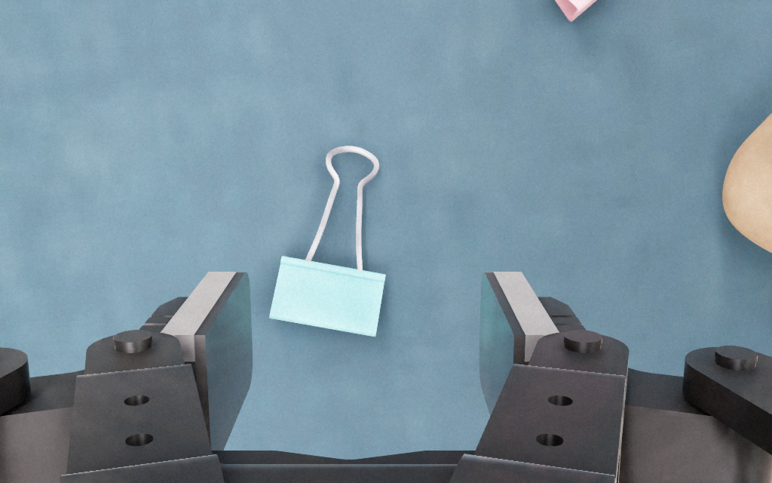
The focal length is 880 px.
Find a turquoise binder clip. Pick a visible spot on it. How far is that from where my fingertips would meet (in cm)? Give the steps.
Where the fingertips would meet: at (365, 332), depth ≈ 15.8 cm
Turquoise binder clip: at (347, 297), depth ≈ 25.5 cm
Ahead = object depth − fingertip depth = 25.5 − 15.8 = 9.7 cm
Right of the fingertips ≈ -0.8 cm
Down from the fingertips ≈ 0.0 cm
Straight-line distance = √(ahead² + right² + down²) = √(9.7² + (-0.8)² + 0.0²) = 9.7 cm
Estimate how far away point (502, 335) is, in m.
0.14
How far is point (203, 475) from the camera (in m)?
0.07
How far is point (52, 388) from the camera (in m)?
0.12
